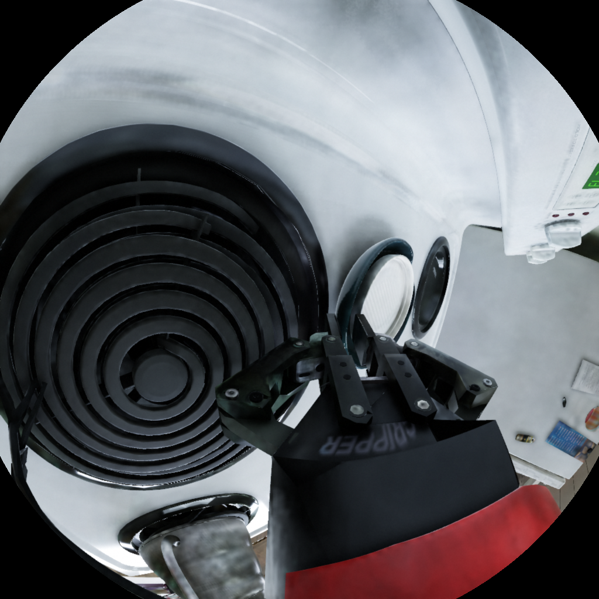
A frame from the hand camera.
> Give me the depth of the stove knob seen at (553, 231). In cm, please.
12.6 cm
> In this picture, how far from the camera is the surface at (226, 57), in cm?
6.8 cm
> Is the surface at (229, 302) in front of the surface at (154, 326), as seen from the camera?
no
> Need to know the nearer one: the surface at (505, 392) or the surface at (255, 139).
the surface at (255, 139)
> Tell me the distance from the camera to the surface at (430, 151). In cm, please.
17.8 cm
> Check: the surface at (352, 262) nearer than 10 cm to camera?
no
